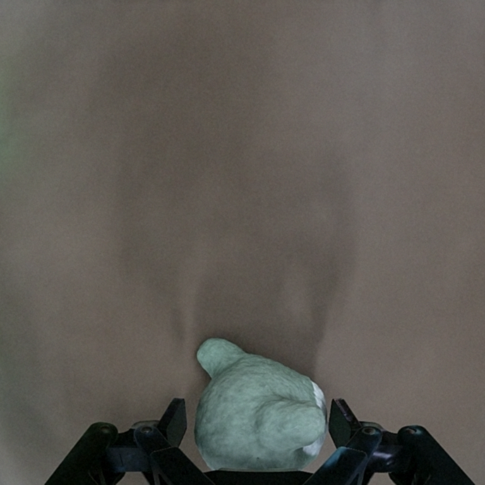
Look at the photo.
So is the surface at (107,184) left of the fingers, or right of them?
left
What left/right and up/down correction puts the surface at (428,348) dead ahead of the jaws? In cm, please.
13.3 cm to the right and 2.1 cm up
If I want the jaws centered on the surface at (187,289) vertically in the wrist view, how far up or down do I go? In cm, please.
7.2 cm up
Should the TCP slide left or right to align with the surface at (187,289)?
left
How far forward, along the gripper's axis, is the surface at (107,184) from the tips of the jaws? In cm, please.
about 1.0 cm
